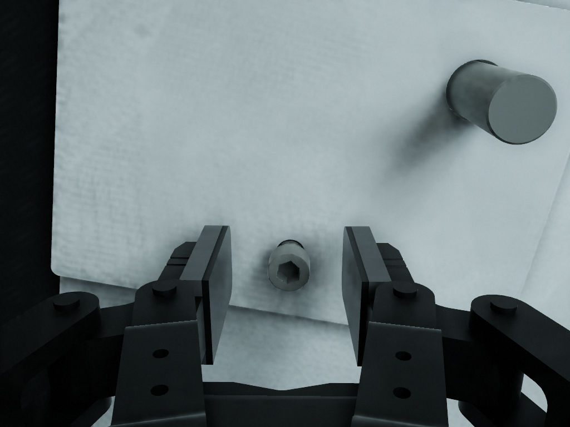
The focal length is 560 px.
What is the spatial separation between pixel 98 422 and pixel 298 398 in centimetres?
16.1

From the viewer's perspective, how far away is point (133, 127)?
6.46 inches

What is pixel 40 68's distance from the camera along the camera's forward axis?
180 mm

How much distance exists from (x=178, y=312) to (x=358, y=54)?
0.089m

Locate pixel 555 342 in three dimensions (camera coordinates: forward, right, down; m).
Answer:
(0.098, 0.048, 0.023)

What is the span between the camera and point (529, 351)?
9.5 cm

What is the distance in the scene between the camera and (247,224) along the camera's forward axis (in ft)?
0.567

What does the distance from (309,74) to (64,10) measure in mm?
70

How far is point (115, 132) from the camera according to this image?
165 mm

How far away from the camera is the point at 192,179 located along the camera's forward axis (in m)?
0.169

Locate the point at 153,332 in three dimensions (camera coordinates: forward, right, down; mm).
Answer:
(92, -22, 20)

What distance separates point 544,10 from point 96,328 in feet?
0.451

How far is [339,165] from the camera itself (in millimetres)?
165

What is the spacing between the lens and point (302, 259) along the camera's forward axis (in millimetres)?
160

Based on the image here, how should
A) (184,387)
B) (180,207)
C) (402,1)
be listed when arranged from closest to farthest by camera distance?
(184,387), (402,1), (180,207)

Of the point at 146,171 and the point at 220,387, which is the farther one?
the point at 146,171

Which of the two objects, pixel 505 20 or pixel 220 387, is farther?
pixel 505 20
